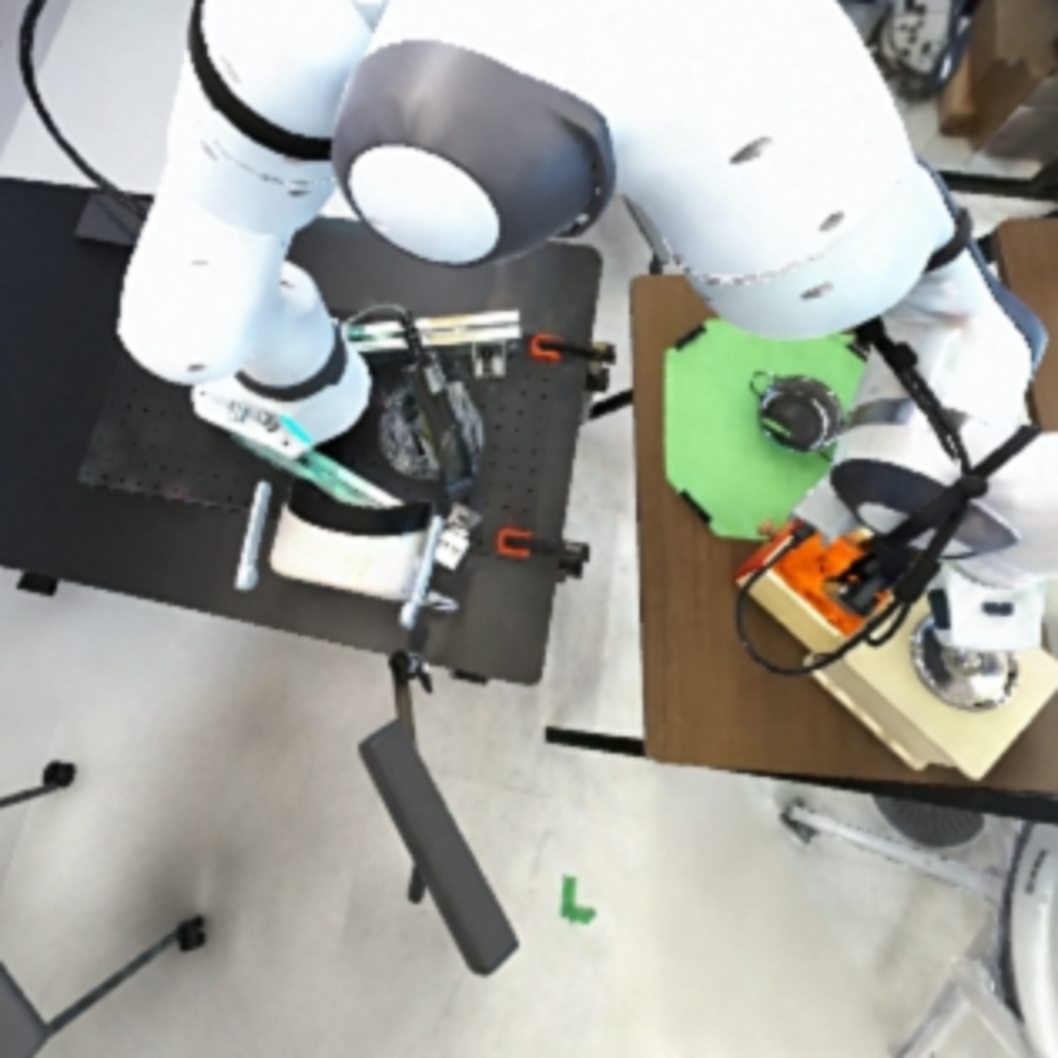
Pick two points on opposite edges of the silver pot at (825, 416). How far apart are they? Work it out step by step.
Actual size: about 9.8 cm
Edge pixels: (786, 451), (803, 376)
Size in pixels = sqrt((803 - 786)^2 + (451 - 376)^2) = 77 px
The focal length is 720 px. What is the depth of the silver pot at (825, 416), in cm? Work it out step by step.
Depth = focal length * actual size / size in pixels = 720 * 9.8 / 77 = 91.6 cm
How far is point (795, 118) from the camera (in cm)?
27.9
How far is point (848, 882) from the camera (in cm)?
134.5
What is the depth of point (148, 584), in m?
0.92
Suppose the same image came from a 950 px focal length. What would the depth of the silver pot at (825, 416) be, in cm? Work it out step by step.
Depth = focal length * actual size / size in pixels = 950 * 9.8 / 77 = 120.9 cm
